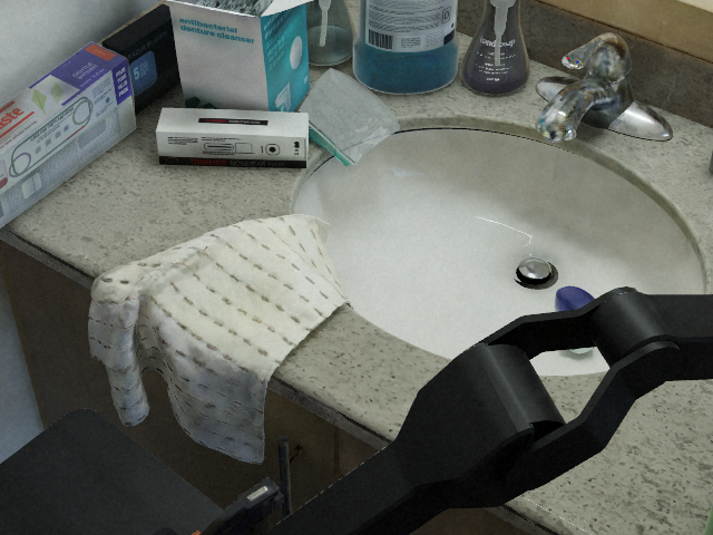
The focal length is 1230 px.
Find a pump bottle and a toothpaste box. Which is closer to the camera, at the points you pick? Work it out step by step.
Pump bottle: at (501, 74), depth ≈ 135.3 cm
Toothpaste box: at (52, 144), depth ≈ 119.8 cm
Comparison: 119.8 < 135.3
Closer: toothpaste box
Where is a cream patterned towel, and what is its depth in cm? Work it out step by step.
Location: (233, 283)
Edges: (195, 238), (262, 461)
Apparent size = √((262 - 195)² + (461 - 238)²) = 233 px
True size ≈ 22.0 cm
Distance = focal length · true size / apparent size = 1230 · 22.0 / 233 = 116.1 cm
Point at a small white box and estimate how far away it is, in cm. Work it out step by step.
Location: (225, 147)
Edges: (156, 136), (308, 140)
Apparent size = √((308 - 156)² + (140 - 136)²) = 152 px
True size ≈ 15.6 cm
Distance = focal length · true size / apparent size = 1230 · 15.6 / 152 = 126.2 cm
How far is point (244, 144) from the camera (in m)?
1.255
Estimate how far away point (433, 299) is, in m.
1.324
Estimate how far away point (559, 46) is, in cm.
138.6
